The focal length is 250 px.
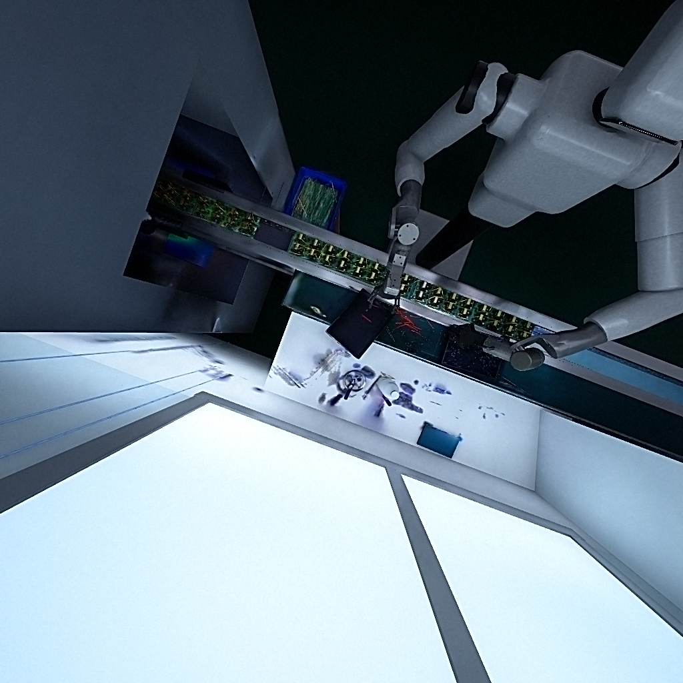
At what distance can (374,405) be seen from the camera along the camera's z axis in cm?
112.9

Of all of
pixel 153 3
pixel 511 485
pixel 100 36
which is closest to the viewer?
pixel 100 36

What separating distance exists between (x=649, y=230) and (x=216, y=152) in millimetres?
1705

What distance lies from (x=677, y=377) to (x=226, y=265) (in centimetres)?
212.4

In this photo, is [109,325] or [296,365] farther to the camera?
[296,365]

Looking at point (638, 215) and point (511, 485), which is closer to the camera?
point (638, 215)

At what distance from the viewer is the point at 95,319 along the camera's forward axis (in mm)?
622

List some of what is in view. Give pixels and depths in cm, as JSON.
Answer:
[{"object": "conveyor rail", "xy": [269, 253], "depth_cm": 103.4}, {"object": "teal box", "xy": [427, 438], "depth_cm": 112.2}, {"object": "green circuit board panel", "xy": [474, 309], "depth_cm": 105.3}, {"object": "black tray", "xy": [343, 328], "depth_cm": 100.2}]

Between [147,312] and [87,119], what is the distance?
0.466 m

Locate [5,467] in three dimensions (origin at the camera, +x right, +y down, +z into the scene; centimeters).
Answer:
(-48.9, 18.4, 36.3)

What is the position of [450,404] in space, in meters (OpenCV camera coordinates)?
(0.493, 0.285, 1.131)

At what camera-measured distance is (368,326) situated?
1010 mm

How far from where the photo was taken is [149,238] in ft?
4.289

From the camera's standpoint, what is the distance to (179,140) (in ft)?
4.240

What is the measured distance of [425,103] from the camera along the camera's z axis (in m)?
1.787

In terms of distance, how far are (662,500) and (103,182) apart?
63.54 inches

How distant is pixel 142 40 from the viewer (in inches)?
19.77

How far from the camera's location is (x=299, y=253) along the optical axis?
1.024 m
